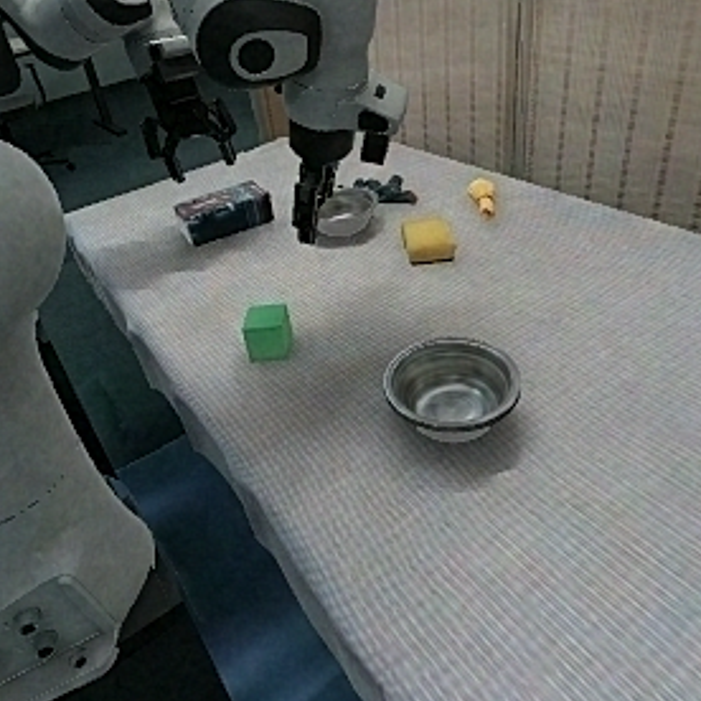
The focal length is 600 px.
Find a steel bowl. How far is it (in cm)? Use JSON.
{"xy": [463, 394], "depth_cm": 62.9}
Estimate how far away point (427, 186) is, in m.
1.117
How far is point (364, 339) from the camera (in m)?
0.750
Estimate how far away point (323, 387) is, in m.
0.684
